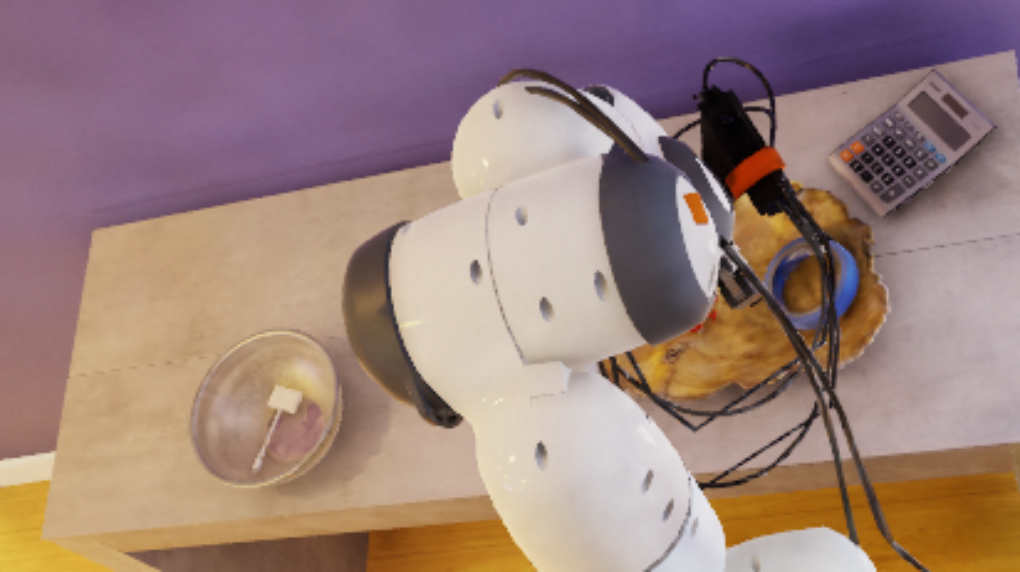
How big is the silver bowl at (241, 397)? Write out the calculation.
Physical size ≈ 18.0 cm
Edges: (264, 331), (264, 484)
Size in the image = 484 - 331 = 153 px
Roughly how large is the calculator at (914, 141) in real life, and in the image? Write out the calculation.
Physical size ≈ 14.5 cm
Edges: (855, 190), (966, 99)
Size in the image = √((966 - 855)² + (190 - 99)²) = 144 px
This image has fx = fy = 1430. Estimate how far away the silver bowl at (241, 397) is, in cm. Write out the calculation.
Distance from the camera = focal length × physical size / size in the image = 1430 × 18.0 / 153 = 168.2 cm
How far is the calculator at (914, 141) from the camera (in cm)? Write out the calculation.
Distance from the camera = focal length × physical size / size in the image = 1430 × 14.5 / 144 = 144.0 cm
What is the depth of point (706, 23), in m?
1.56
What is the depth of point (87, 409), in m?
1.86
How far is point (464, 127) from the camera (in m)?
0.87
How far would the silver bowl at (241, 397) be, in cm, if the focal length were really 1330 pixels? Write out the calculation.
Distance from the camera = focal length × physical size / size in the image = 1330 × 18.0 / 153 = 156.5 cm
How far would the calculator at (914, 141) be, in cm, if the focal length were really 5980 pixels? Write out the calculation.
Distance from the camera = focal length × physical size / size in the image = 5980 × 14.5 / 144 = 602.2 cm
